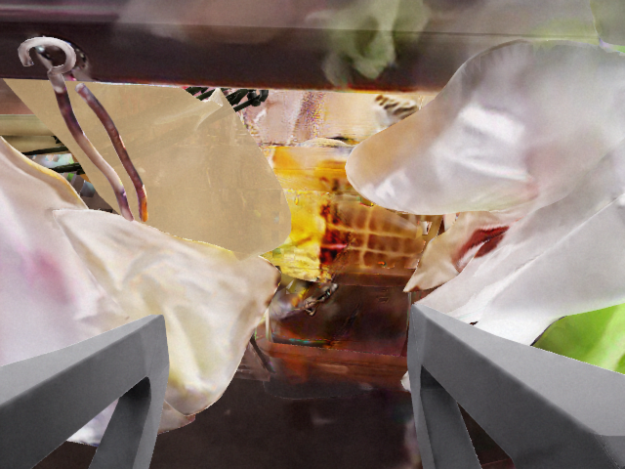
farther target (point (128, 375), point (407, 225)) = point (407, 225)
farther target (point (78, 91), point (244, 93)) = point (244, 93)
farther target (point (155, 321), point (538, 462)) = point (155, 321)
